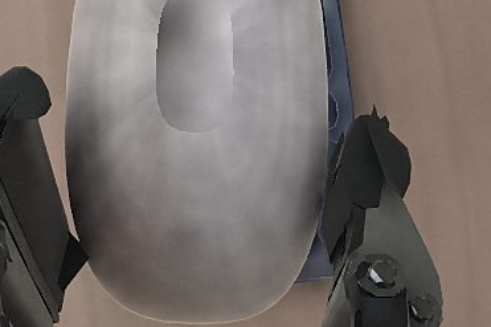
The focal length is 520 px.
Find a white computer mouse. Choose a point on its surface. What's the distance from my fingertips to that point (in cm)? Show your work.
Where the fingertips would meet: at (196, 127), depth ≈ 13.2 cm
White computer mouse: at (195, 41), depth ≈ 11.3 cm
Ahead = object depth - fingertip depth = 11.3 - 13.2 = -1.9 cm
Right of the fingertips ≈ 0.0 cm
Down from the fingertips ≈ -1.8 cm
Straight-line distance = √(ahead² + right² + down²) = √((-1.9)² + 0.0² + (-1.8)²) = 2.6 cm
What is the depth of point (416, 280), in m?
0.091
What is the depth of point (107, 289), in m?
0.131
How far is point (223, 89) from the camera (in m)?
0.112
